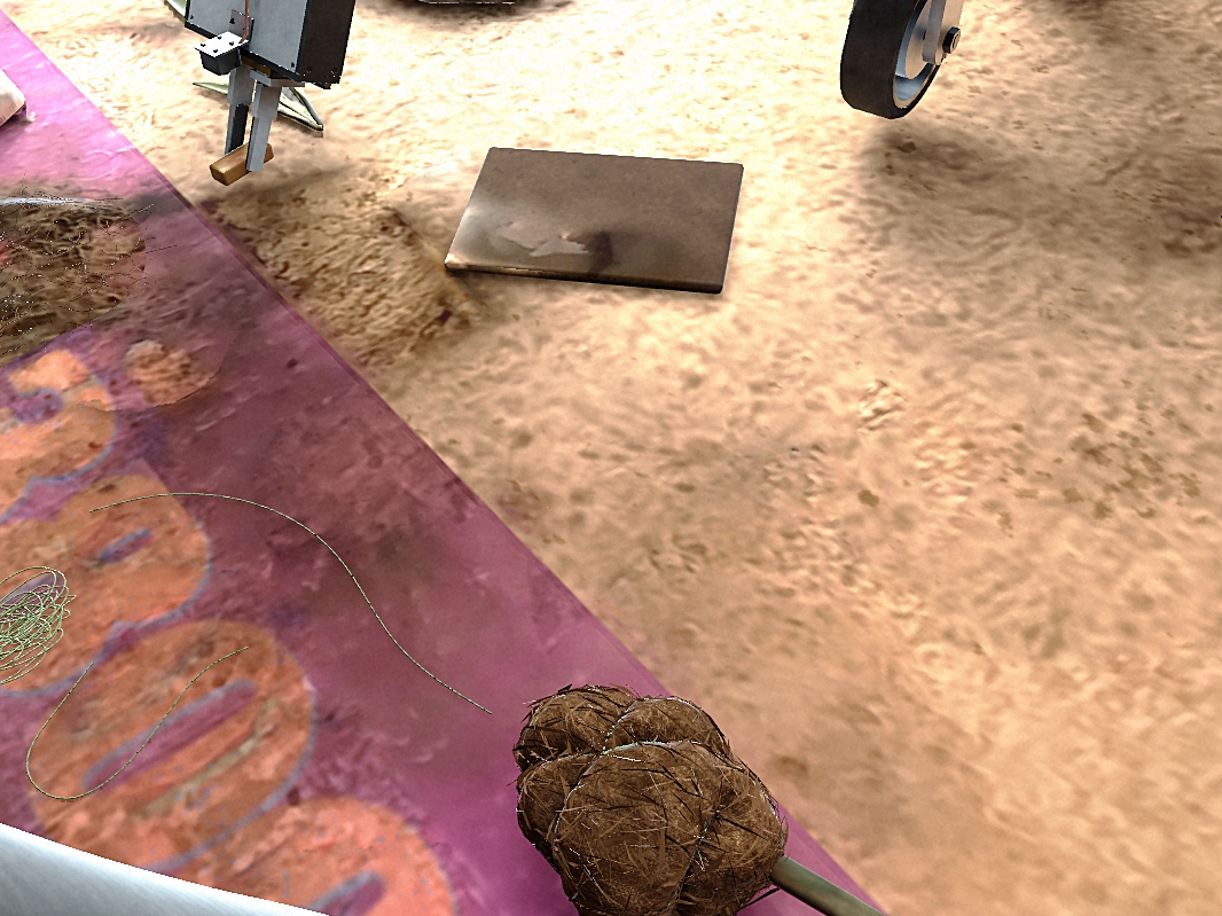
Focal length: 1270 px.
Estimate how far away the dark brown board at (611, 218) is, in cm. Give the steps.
Real span ≈ 23.4 cm
Endpoints: (466, 205), (733, 229)
Apparent span = √((733 - 466)² + (229 - 205)²) = 268 px
Depth = focal length · real span / apparent span = 1270 · 23.4 / 268 = 110.9 cm
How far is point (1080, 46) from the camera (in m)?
1.218
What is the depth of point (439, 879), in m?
0.728
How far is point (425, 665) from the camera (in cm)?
82.4
